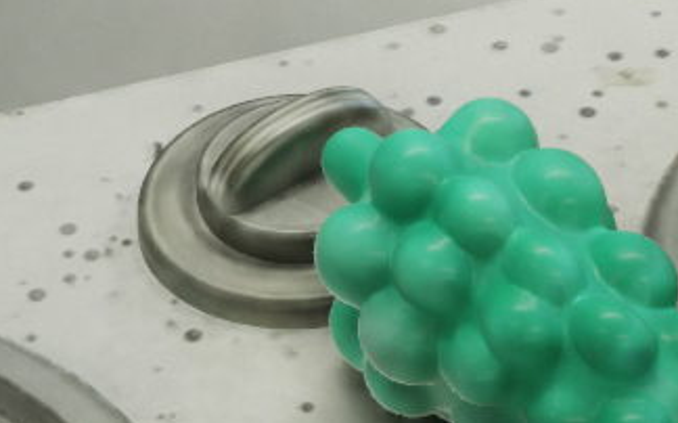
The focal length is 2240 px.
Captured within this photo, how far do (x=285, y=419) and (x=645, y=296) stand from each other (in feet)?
0.194

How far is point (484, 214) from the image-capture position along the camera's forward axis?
0.304 m

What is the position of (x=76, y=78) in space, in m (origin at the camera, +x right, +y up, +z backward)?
(-0.160, 0.081, -1.358)

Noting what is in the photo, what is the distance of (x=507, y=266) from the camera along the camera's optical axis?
11.97 inches

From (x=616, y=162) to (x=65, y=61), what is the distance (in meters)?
1.024

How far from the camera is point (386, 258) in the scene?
12.35 inches

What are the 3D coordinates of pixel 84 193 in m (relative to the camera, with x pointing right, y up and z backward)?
(-0.043, 0.003, -0.374)

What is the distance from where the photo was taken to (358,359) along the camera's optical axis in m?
0.330

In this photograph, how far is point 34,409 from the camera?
0.320 m

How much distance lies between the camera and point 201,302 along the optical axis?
349mm

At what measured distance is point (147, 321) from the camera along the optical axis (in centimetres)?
34.9

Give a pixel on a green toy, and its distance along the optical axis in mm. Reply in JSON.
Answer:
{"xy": [511, 346], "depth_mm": 300}

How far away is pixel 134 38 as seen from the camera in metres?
1.387
